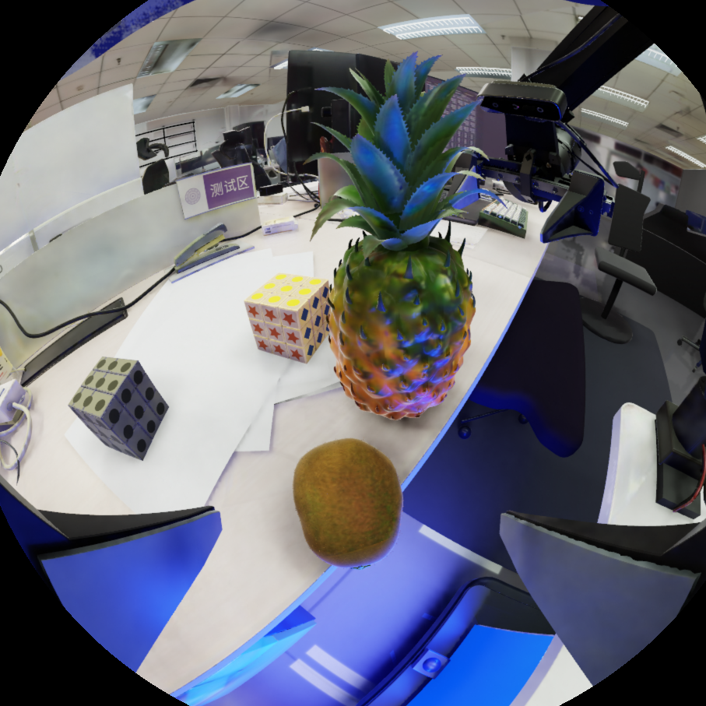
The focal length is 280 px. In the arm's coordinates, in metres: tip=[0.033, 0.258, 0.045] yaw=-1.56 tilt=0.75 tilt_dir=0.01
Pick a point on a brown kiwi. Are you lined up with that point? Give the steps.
Brown kiwi: at (360, 482)
Where the gripper would land if lowered straight down: (356, 554)
Offset right in the picture ≈ 0.001 m
Offset up in the picture ≈ 0.031 m
Picture right, in the arm's axes = (cos(yaw), sin(yaw)) = (cos(-1.56), sin(-1.56)) = (0.011, -1.000)
Picture up, in the arm's axes = (-sin(yaw), cos(yaw)) = (1.000, 0.011)
Move = offset right * picture right + offset up * picture up = 0.001 * (0.011, -1.000) + 0.031 * (1.000, 0.011) = (0.031, -0.001) m
New position = tip + move = (0.033, 0.258) + (0.031, -0.001) = (0.064, 0.257) m
Length of the move = sqrt(0.031^2 + (-0.001)^2) = 0.031 m
Lined up (within 0.02 m)? 0.031 >= 0.02, so no
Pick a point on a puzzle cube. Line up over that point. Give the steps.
Puzzle cube: at (120, 393)
Where the gripper would land if lowered straight down: (356, 554)
Offset right in the picture ≈ -0.173 m
Offset up in the picture ≈ 0.069 m
Picture right, in the arm's axes = (cos(yaw), sin(yaw)) = (cos(-1.56), sin(-1.56)) = (0.011, -1.000)
Picture up, in the arm's axes = (-sin(yaw), cos(yaw)) = (1.000, 0.011)
Move = offset right * picture right + offset up * picture up = -0.173 * (0.011, -1.000) + 0.069 * (1.000, 0.011) = (0.067, 0.174) m
New position = tip + move = (0.033, 0.258) + (0.067, 0.174) = (0.100, 0.432) m
Length of the move = sqrt(0.067^2 + 0.174^2) = 0.186 m
Lined up before the move (within 0.02 m)? 0.186 >= 0.02, so no
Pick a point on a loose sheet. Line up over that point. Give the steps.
Loose sheet: at (286, 261)
Where the gripper would land if lowered straight down: (356, 554)
Offset right in the picture ≈ -0.134 m
Offset up in the picture ≈ 0.393 m
Picture right, in the arm's axes = (cos(yaw), sin(yaw)) = (cos(-1.56), sin(-1.56)) = (0.011, -1.000)
Picture up, in the arm's axes = (-sin(yaw), cos(yaw)) = (1.000, 0.011)
Move = offset right * picture right + offset up * picture up = -0.134 * (0.011, -1.000) + 0.393 * (1.000, 0.011) = (0.392, 0.138) m
New position = tip + move = (0.033, 0.258) + (0.392, 0.138) = (0.425, 0.396) m
Length of the move = sqrt(0.392^2 + 0.138^2) = 0.416 m
Lined up before the move (within 0.02 m)? 0.416 >= 0.02, so no
